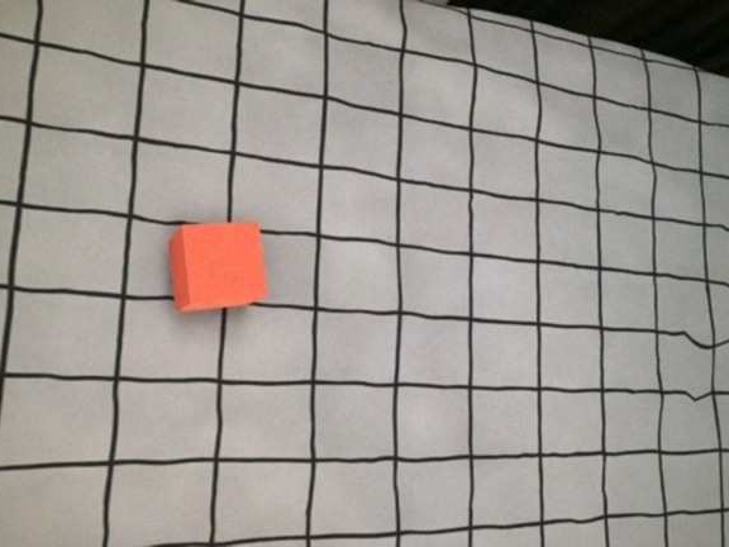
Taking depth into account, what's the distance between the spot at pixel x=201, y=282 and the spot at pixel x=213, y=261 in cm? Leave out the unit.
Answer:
1.1
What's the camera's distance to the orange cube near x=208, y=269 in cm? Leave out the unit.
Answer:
31.6
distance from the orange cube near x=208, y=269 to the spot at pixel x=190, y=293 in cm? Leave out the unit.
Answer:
1.3
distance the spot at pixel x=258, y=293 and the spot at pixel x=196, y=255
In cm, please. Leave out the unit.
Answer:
3.3
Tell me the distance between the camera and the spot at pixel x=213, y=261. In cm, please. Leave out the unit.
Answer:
31.7
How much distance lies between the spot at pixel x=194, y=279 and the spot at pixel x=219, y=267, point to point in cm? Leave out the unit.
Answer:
1.2
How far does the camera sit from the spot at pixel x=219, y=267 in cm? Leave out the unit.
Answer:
31.8
